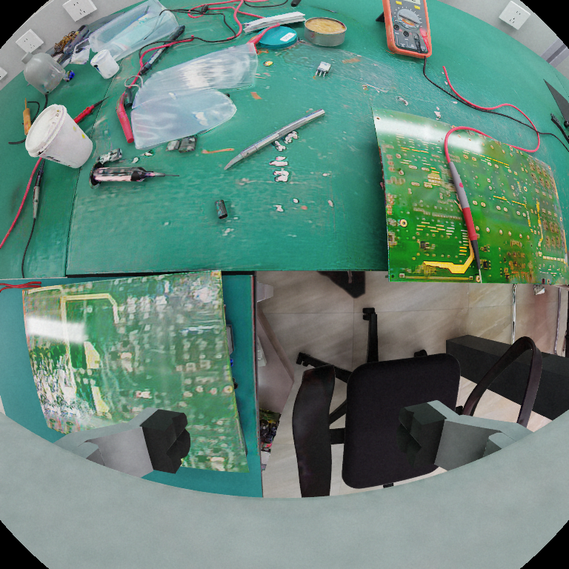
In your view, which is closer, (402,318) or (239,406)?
(239,406)

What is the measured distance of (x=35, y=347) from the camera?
229 millimetres

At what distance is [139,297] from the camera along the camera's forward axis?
0.226 meters

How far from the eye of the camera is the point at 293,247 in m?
0.261

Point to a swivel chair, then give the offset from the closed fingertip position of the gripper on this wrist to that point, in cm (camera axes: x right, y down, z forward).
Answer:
[364,424], offset (19.2, 28.8, 45.3)

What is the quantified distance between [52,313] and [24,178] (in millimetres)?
324

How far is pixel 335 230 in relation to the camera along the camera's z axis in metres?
0.260

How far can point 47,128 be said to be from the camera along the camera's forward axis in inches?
6.97

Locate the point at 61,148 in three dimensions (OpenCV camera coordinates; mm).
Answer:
(-294, -179, 208)

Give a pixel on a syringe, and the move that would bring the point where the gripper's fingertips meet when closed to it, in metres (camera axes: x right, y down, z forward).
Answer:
[95, 172], offset (-0.249, -0.199, 0.166)

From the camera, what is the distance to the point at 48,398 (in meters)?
0.227

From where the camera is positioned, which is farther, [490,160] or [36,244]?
[36,244]

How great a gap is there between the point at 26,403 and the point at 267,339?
2.355 ft

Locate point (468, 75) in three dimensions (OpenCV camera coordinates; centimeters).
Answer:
(33.7, -38.1, 26.4)

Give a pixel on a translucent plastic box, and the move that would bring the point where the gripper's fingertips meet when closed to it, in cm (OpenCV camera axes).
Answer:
(156,26), offset (-23.7, -52.5, 16.8)

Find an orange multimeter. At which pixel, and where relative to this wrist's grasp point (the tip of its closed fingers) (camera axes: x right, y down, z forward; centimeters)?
(404, 40), offset (18.7, -43.8, 15.7)

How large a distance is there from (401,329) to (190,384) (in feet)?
3.186

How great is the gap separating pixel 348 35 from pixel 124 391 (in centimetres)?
60.5

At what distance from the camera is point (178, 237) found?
0.264 metres

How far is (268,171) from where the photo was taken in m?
0.264

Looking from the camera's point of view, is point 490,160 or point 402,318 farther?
point 402,318

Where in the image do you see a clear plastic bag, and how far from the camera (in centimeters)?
(220, 68), 25.6 centimeters
